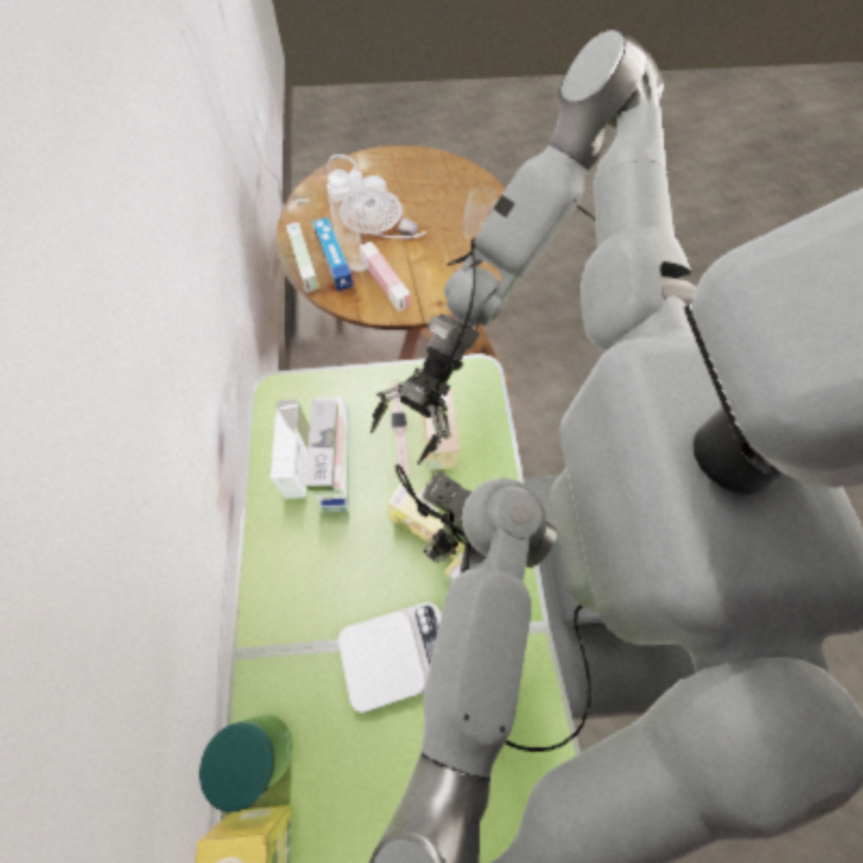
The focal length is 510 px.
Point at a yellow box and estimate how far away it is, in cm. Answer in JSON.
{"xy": [260, 838], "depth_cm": 69.1}
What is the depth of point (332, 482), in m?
0.946
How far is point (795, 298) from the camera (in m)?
0.279
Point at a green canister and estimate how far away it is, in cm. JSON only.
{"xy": [221, 778], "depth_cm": 72.9}
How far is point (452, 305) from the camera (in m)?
0.838
